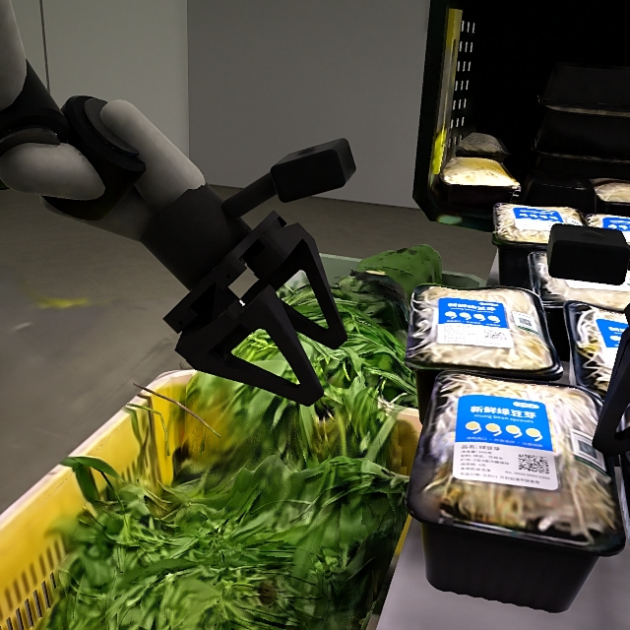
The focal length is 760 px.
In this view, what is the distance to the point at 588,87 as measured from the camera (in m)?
1.18

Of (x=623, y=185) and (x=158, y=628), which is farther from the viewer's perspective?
(x=623, y=185)

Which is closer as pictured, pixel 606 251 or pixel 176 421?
pixel 606 251

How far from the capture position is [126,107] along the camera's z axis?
0.43 m

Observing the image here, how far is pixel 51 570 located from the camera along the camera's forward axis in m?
0.85

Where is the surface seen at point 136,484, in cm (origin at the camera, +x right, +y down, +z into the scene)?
(-23.7, 22.6, 100.5)

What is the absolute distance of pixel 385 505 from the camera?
894 millimetres

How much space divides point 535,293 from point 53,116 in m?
0.50

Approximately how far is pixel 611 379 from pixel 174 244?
28.3 centimetres

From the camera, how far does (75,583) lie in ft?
2.84

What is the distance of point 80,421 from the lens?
1986mm

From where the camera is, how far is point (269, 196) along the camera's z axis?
45.9cm

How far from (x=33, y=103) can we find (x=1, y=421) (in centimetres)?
176.6

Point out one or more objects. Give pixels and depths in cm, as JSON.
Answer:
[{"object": "sprout pack", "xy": [511, 461], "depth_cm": 45.8}]

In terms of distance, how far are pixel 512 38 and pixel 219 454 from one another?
85.0 cm

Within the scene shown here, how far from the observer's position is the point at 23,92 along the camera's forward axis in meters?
0.38

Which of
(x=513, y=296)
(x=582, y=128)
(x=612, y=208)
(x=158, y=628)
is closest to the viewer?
(x=513, y=296)

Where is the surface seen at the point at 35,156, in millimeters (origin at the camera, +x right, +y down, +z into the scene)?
(-143, -82, 388)
